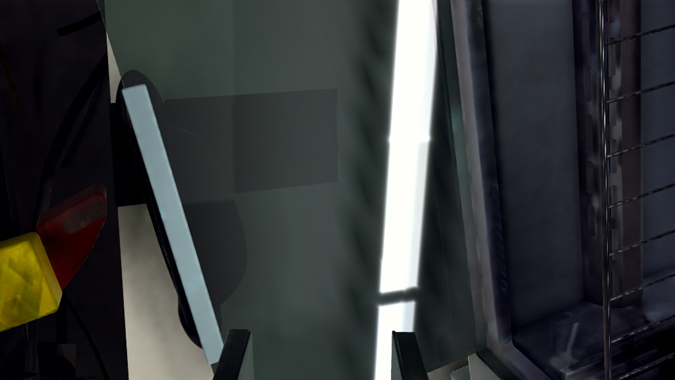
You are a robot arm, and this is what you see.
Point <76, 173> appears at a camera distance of 1021 mm.
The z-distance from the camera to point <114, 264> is 1087 mm.
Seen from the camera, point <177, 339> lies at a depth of 331 mm.
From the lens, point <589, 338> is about 337 mm away.
